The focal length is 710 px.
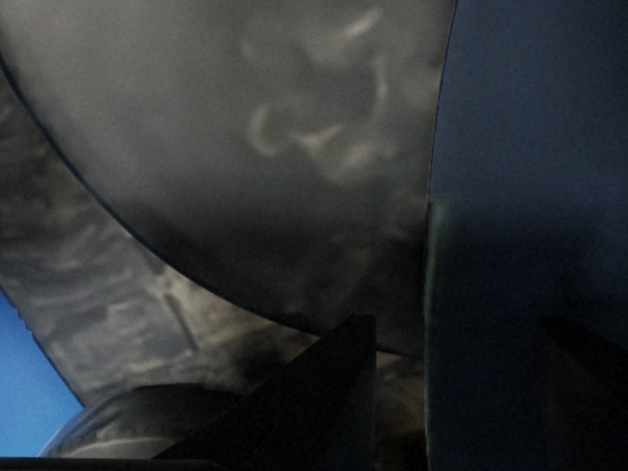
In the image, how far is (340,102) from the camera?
0.362 feet

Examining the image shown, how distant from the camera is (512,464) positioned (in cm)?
12.7

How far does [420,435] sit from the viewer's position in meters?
0.151

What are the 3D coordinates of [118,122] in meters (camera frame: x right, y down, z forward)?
(-0.030, -0.018, 0.114)

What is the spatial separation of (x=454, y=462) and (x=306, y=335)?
0.038m

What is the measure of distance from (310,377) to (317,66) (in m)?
0.050

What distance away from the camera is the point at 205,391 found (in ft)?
0.481

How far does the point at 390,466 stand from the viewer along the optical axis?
154 millimetres

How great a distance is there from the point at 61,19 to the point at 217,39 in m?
0.023

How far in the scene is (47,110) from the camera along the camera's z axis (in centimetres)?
11.4

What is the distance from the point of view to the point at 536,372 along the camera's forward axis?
4.20 inches

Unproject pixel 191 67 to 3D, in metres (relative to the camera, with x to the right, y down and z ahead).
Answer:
(-0.019, -0.026, 0.110)

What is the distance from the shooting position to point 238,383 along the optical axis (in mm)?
149

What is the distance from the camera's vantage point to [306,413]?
73mm

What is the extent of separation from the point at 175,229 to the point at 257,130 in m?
0.022

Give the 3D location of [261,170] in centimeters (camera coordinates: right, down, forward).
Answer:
(-0.8, -1.0, 11.5)

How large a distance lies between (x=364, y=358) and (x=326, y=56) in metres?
0.047

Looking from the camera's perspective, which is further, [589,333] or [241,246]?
[241,246]
